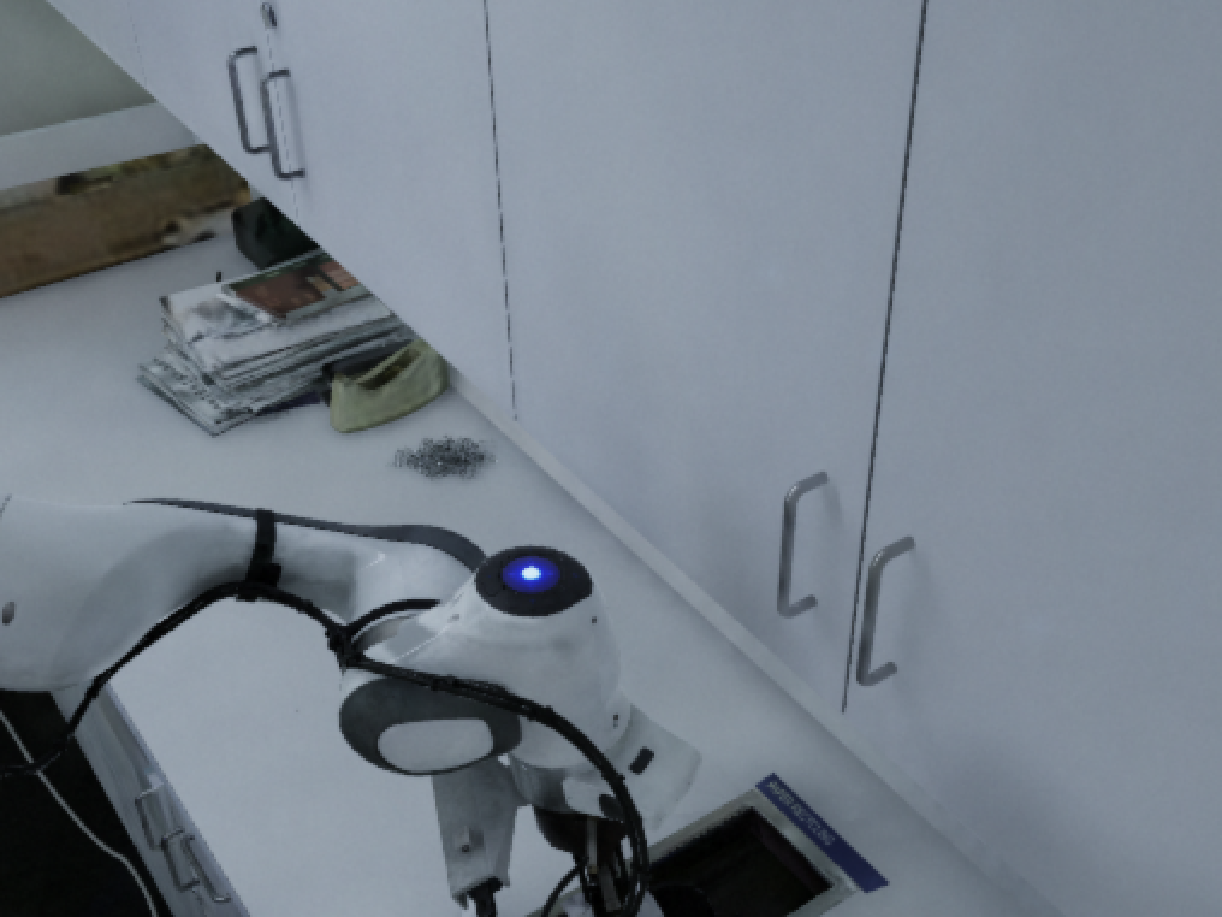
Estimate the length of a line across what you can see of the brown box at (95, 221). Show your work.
Real size ≈ 15.0 cm
Endpoints: (81, 171), (108, 266)
Apparent size = √((108 - 81)² + (266 - 171)²) = 99 px
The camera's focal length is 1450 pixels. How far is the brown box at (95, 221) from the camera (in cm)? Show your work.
Depth = focal length × real size / apparent size = 1450 × 15.0 / 99 = 219.7 cm
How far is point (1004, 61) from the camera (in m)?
0.643
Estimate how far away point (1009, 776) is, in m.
0.834
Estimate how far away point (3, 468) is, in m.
1.891
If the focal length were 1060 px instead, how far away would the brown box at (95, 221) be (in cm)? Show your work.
Depth = focal length × real size / apparent size = 1060 × 15.0 / 99 = 160.6 cm
